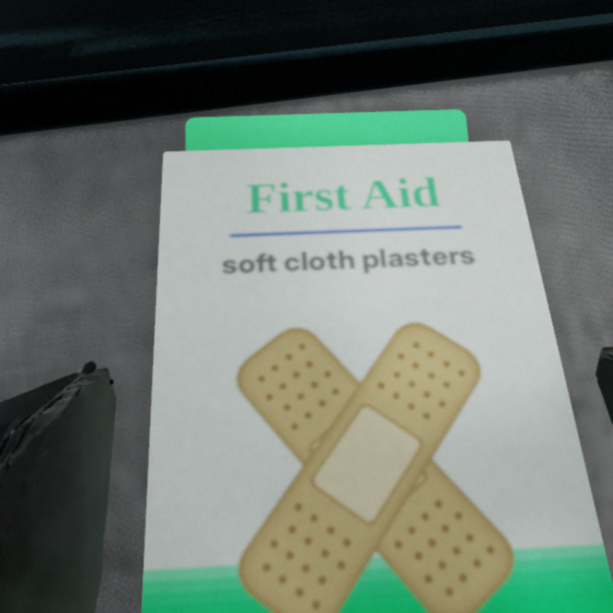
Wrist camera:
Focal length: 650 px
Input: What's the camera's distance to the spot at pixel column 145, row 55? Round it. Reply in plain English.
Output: In camera coordinates, the spot at pixel column 145, row 55 has a depth of 6 inches.
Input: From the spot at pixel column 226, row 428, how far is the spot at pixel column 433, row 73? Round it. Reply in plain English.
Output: The real-world distance between the spot at pixel column 226, row 428 and the spot at pixel column 433, row 73 is approximately 4 inches.
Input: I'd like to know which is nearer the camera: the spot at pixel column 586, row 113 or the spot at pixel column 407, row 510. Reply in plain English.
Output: Checking the spot at pixel column 586, row 113 against the spot at pixel column 407, row 510, the one with less depth is the spot at pixel column 407, row 510.
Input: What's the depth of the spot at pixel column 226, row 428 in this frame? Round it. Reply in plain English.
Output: Judging by eye, the spot at pixel column 226, row 428 is 4 inches from the camera.
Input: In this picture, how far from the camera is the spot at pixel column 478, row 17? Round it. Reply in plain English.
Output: Along the camera's viewing axis, the spot at pixel column 478, row 17 is 7 inches out.
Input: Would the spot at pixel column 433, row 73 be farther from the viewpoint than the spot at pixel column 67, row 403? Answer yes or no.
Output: yes
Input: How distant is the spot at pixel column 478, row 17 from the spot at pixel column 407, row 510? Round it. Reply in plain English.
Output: Between the spot at pixel column 407, row 510 and the spot at pixel column 478, row 17, the distance is 5 inches.
